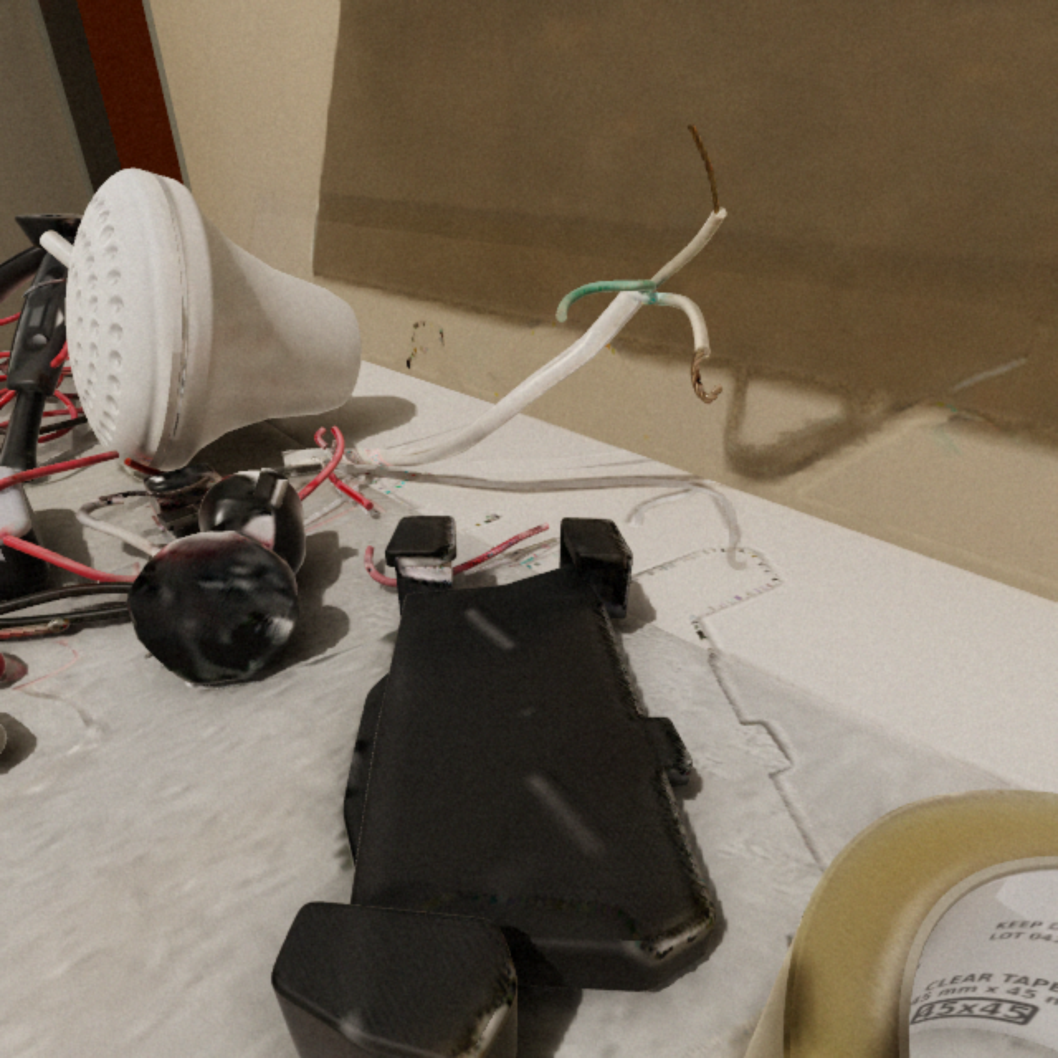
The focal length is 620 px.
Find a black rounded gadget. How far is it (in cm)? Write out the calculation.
Pixel: (240, 569)
Opposite edges: (183, 537), (294, 630)
Size in pixels = √((294 − 183)² + (630 − 537)²) = 145 px
True size ≈ 3.9 cm
Depth = focal length × true size ÷ size in pixels = 620 × 3.9 ÷ 145 = 16.7 cm
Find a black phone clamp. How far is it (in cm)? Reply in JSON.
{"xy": [561, 880], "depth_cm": 11.1}
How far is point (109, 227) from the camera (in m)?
0.247
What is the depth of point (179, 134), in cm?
107.0
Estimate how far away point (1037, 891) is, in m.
0.088
